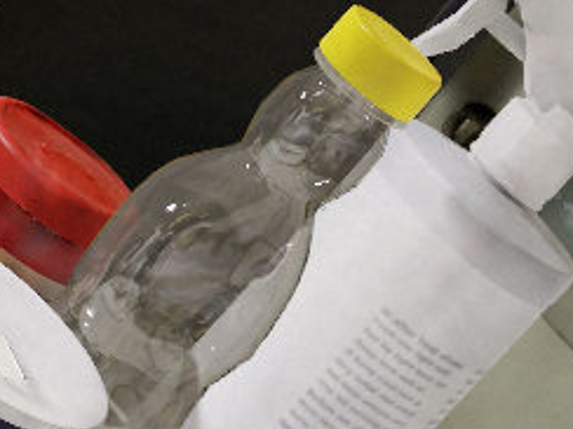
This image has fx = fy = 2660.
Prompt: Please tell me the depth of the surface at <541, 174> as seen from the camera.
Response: 0.881 m

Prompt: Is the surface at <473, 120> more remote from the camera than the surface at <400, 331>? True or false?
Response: true

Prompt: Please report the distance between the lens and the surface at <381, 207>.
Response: 0.873 m

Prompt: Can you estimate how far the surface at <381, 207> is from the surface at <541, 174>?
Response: 0.054 m

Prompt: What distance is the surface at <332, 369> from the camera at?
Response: 0.874 m

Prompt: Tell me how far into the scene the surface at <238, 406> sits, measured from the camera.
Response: 0.884 m

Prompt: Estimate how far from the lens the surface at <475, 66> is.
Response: 2.391 m

